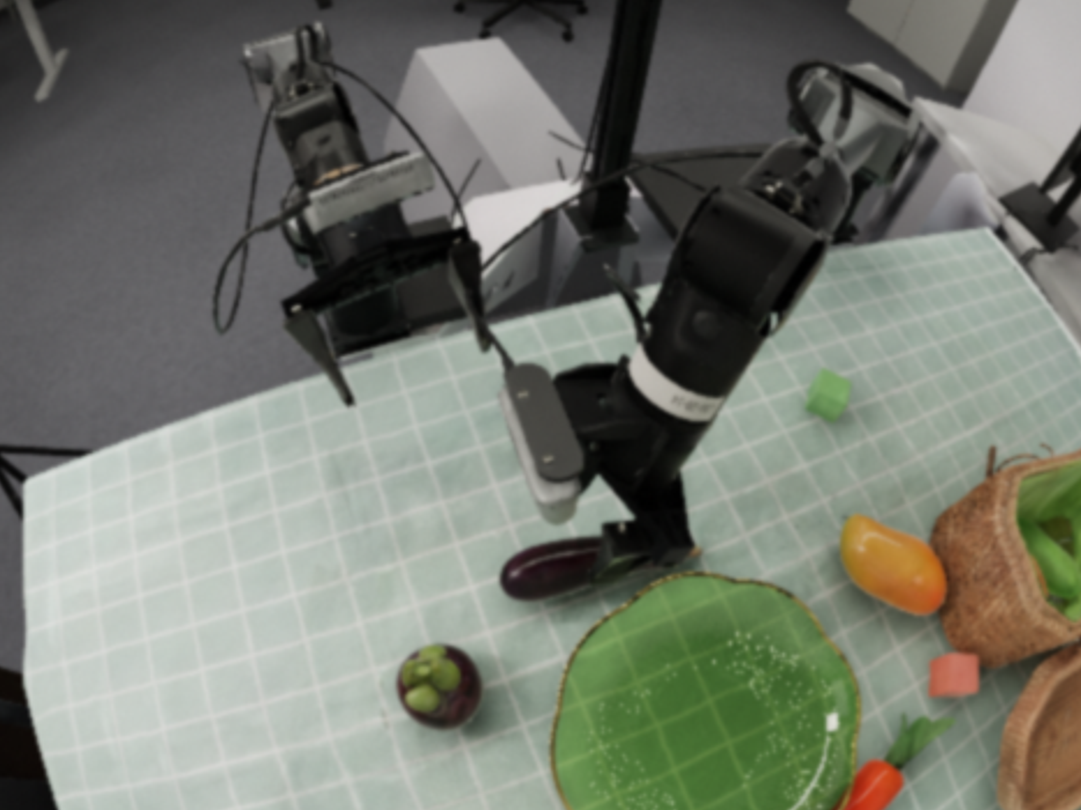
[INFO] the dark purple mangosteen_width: 6.3 cm
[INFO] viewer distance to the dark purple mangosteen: 40.7 cm
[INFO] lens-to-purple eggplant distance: 46.0 cm
